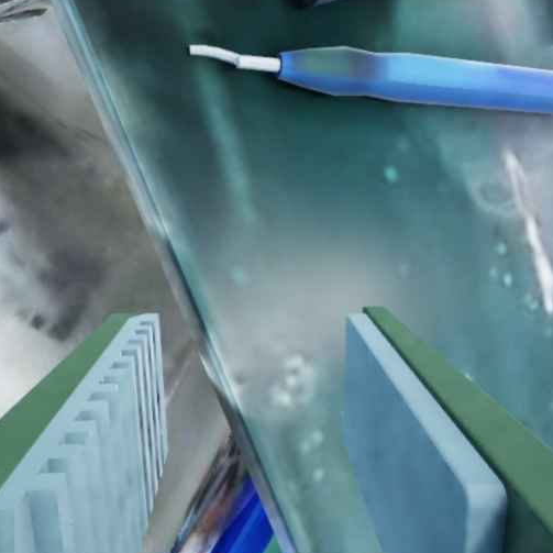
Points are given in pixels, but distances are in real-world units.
Q1. how far between pixel (41, 484) and pixel (306, 236)
A1. 113 millimeters

Q2. distance from camera to pixel (306, 236)?
A2. 143 millimeters

Q3. How far into the scene is pixel (41, 484), counting from the camera?
A3. 36 millimeters

Q4. Estimate the distance that separates pixel (36, 52) and pixel (524, 153).
A4. 366 millimeters

Q5. camera distance: pixel (524, 153) less than pixel (289, 480)?
A5. no

Q6. What distance separates pixel (36, 52) from the camera?
A6. 388 millimeters

Q7. So how far away from us is pixel (229, 520) in this picture?
A7. 356 millimeters

